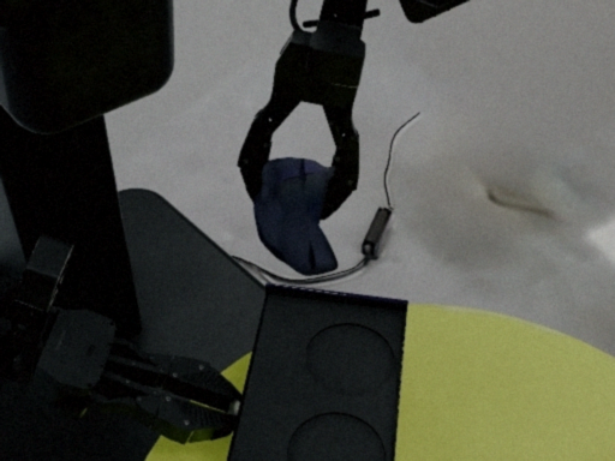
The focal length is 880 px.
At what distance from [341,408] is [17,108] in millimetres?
410

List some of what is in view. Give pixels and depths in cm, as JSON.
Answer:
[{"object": "dark blue cloth", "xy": [287, 178], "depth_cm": 87.9}]

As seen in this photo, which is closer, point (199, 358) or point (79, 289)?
point (79, 289)

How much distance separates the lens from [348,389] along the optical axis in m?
0.796

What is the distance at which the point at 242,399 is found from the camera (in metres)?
0.786

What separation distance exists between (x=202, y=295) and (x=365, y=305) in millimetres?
653

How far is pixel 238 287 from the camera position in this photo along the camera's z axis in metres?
1.487

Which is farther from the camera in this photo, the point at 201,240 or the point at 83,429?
the point at 201,240

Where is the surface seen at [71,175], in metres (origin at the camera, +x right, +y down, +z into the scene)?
(-0.303, -0.070, 1.124)

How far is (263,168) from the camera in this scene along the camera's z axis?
0.877 m

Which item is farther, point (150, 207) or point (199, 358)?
point (150, 207)

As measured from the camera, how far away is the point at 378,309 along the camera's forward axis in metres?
0.861

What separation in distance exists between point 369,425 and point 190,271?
79.1 centimetres

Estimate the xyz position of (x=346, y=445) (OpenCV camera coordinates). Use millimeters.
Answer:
(34, 186, 755)

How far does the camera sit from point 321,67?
0.738m

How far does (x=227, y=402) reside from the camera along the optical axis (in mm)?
821

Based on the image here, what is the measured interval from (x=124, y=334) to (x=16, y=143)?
0.443 metres

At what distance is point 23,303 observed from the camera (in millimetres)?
720
